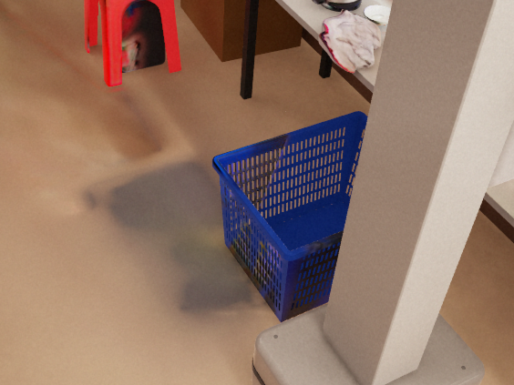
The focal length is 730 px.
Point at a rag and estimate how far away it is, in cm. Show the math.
Position in the image: (347, 53)
Edge pixels: (321, 29), (373, 51)
Apparent size = sqrt((373 - 321)^2 + (51 - 29)^2) = 56 px
True size: about 17.7 cm
Depth = focal length * true size / apparent size = 730 * 17.7 / 56 = 230.7 cm
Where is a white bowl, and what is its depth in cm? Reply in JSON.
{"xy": [382, 14], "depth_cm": 238.7}
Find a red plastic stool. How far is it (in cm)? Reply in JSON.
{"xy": [113, 74], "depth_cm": 321.9}
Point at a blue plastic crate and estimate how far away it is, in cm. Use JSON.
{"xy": [295, 259], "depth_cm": 212.7}
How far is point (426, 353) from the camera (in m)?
1.967
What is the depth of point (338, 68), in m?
3.414
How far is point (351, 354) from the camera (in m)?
1.873
